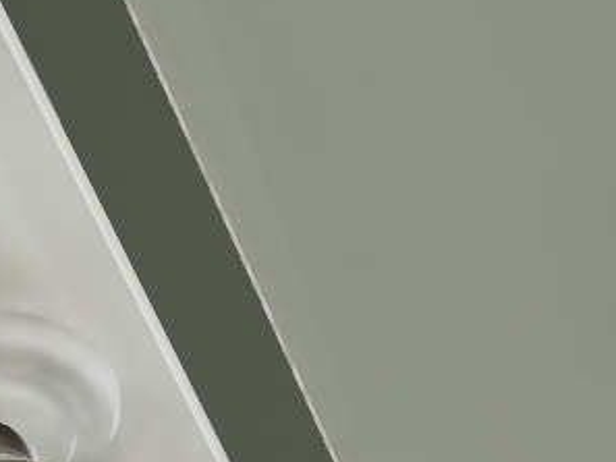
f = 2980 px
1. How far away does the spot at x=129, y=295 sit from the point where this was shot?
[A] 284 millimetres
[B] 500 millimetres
[B]
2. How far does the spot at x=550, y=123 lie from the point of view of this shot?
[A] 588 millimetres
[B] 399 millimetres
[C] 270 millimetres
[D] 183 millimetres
[C]
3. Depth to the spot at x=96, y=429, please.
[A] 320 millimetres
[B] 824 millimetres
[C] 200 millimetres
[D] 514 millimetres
[D]
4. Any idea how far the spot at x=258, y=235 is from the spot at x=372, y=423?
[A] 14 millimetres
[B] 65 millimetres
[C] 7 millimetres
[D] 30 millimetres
[D]
